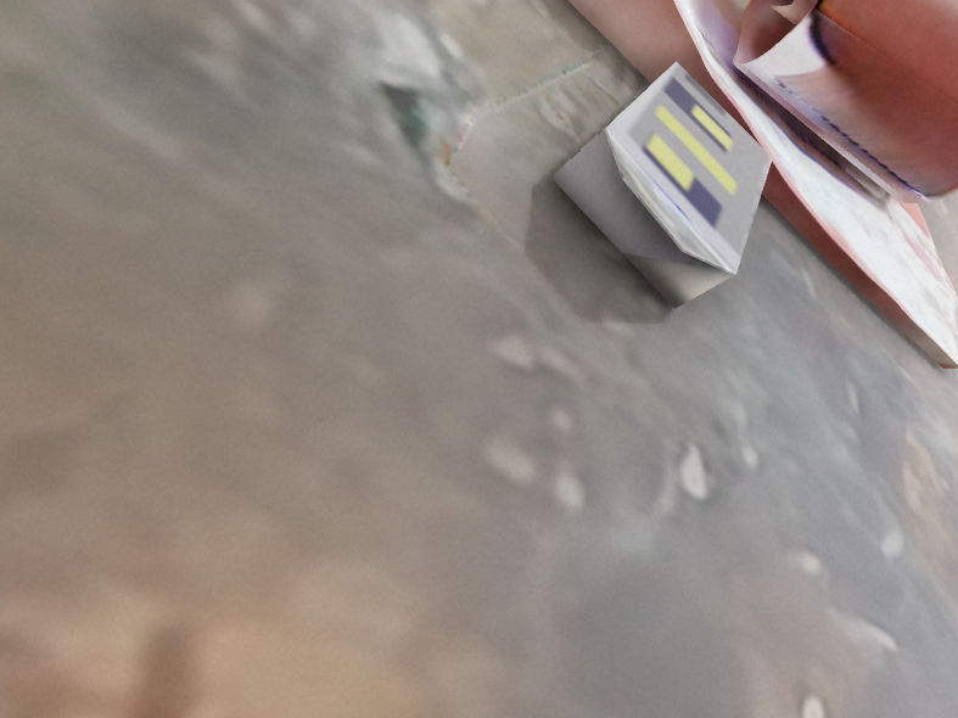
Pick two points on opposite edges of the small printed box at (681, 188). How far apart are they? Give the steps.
Real size ~ 4.9 cm
Opposite edges: (615, 118), (742, 252)
Size in the image = sqrt((742 - 615)**2 + (252 - 118)**2) = 185 px
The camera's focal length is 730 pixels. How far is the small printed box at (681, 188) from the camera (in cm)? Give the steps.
Depth = focal length * real size / size in the image = 730 * 4.9 / 185 = 19.3 cm
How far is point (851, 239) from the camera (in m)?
0.266
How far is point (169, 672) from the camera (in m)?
0.100
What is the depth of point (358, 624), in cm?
11.7
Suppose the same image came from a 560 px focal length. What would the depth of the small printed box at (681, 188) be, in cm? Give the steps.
Depth = focal length * real size / size in the image = 560 * 4.9 / 185 = 14.8 cm
